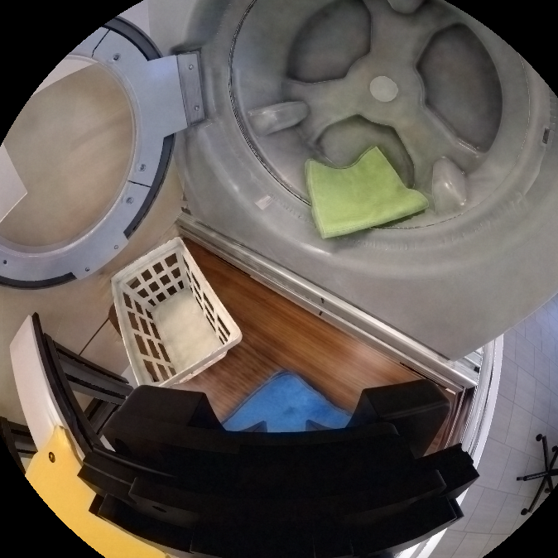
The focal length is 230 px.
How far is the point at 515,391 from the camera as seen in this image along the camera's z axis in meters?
0.775

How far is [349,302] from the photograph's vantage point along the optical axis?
0.214 metres

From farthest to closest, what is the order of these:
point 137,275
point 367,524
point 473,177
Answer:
point 137,275
point 473,177
point 367,524

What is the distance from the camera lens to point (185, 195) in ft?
0.870

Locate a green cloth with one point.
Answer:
(372, 178)

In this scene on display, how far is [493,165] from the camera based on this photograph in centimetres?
10.1

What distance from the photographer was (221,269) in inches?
11.58

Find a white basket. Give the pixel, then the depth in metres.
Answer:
(187,334), 0.238 metres

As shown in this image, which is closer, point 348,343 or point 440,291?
point 440,291

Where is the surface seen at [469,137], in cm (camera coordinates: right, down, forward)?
(17.4, -13.8, 12.8)

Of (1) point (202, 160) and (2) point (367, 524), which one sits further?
(1) point (202, 160)

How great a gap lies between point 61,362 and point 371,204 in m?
0.385

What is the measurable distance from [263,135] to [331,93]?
0.275 feet

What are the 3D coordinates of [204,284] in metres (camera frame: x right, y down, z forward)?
(-0.073, 0.005, 0.212)

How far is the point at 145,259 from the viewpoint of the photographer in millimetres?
228

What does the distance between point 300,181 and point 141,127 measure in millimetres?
161

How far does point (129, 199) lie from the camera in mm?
171

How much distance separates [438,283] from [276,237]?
0.147 metres

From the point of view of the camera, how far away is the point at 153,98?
4.87 inches
